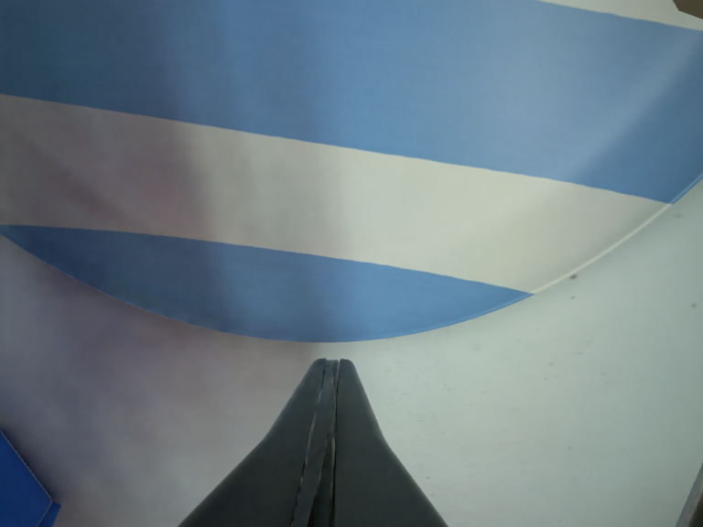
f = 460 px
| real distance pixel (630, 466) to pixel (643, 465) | 0.2 inches |
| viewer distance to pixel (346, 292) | 4.8 inches |
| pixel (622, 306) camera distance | 5.3 inches |
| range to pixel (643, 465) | 6.7 inches |
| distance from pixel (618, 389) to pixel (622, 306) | 1.3 inches |
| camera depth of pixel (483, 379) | 5.8 inches |
